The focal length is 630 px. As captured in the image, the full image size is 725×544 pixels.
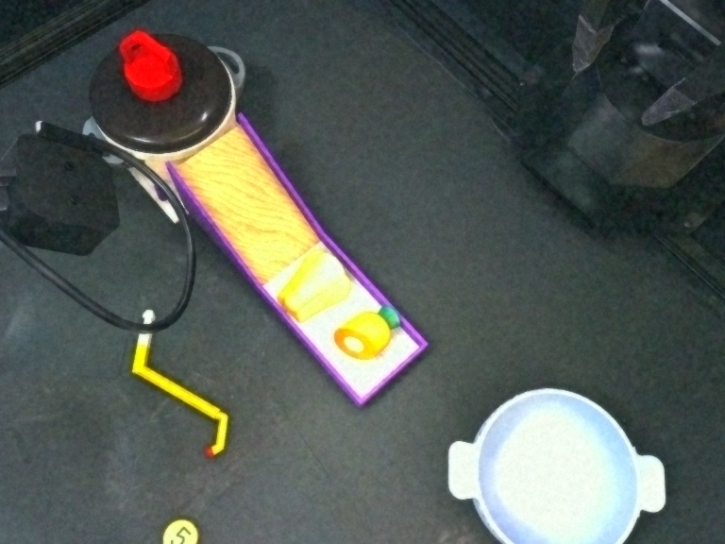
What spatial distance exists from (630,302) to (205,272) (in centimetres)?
36.7

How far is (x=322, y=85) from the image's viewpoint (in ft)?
1.984

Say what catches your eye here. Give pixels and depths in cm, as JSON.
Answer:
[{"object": "stick", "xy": [141, 351], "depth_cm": 49.4}, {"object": "orange toy food", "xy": [378, 327], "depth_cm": 48.4}, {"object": "bowl", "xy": [582, 488], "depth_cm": 48.1}, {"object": "dark pot lid", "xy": [198, 107], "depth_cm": 50.2}]

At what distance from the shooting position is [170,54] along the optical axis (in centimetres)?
47.1

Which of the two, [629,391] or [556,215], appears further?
[556,215]

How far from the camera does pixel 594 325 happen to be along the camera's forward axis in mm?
536

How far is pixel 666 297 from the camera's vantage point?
55.0cm

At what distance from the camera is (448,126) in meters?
0.598

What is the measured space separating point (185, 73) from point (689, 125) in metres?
0.399

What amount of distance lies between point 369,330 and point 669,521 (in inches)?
10.83

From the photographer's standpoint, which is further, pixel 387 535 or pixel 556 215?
pixel 556 215

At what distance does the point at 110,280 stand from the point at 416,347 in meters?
0.260

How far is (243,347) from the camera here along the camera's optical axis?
50.9cm

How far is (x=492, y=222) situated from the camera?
1.852 feet

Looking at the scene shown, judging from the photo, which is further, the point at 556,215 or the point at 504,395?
the point at 556,215

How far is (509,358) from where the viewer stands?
521 millimetres

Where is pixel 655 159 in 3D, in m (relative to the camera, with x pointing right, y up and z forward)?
(0.234, 0.090, 0.500)

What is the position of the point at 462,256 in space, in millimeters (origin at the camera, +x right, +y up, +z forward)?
(88, 14, 551)
